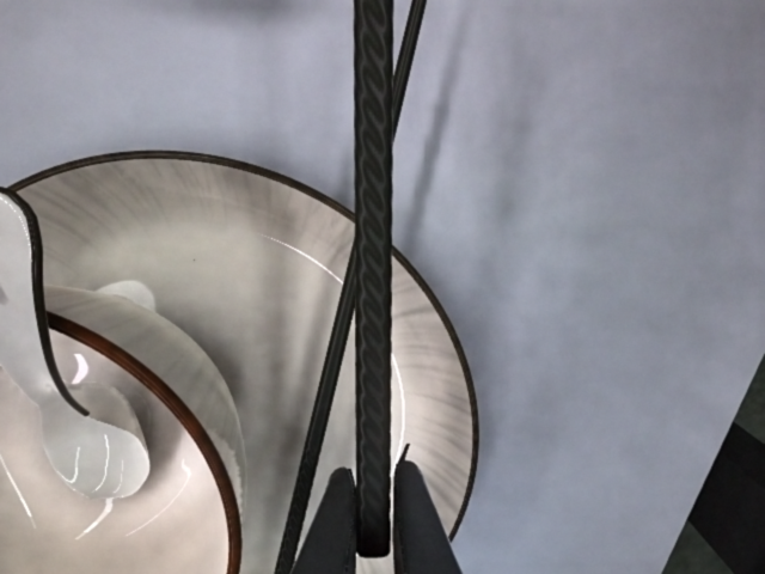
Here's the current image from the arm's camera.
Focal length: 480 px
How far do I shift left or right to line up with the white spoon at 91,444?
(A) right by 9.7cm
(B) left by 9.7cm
(B) left by 9.7cm

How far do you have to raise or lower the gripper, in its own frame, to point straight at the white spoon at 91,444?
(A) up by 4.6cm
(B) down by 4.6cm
(B) down by 4.6cm

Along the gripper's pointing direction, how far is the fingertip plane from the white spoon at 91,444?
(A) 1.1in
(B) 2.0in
(B) 2.0in

